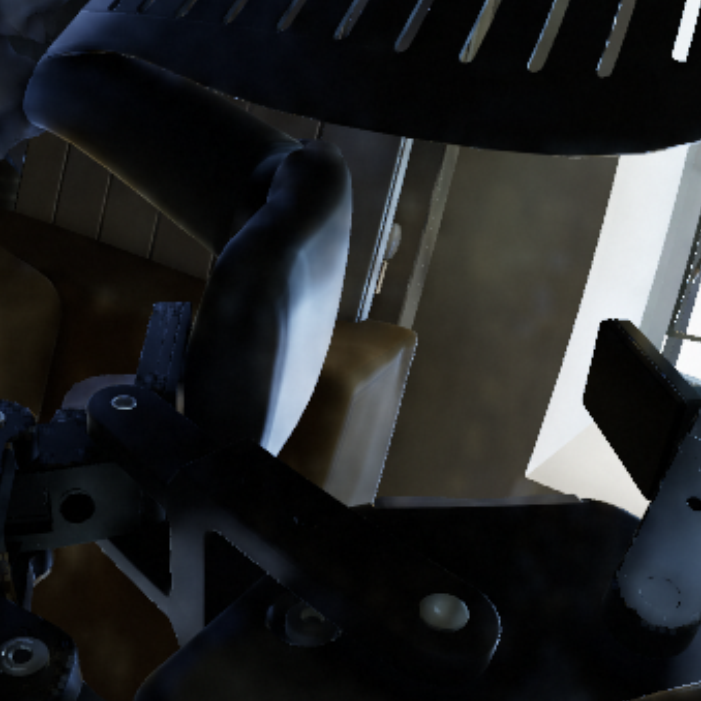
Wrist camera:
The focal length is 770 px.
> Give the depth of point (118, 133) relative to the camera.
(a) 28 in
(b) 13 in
(b) 13 in
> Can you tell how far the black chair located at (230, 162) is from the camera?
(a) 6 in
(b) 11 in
(b) 11 in
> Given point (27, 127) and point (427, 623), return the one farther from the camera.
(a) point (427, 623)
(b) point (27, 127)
(b) point (27, 127)
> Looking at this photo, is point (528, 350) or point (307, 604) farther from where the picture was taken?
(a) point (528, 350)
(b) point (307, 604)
(a) point (528, 350)
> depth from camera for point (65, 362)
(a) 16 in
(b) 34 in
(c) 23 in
(c) 23 in
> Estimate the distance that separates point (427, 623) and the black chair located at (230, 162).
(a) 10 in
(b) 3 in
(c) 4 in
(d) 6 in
(a) 10 in
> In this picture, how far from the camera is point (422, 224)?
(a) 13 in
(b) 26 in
(b) 26 in
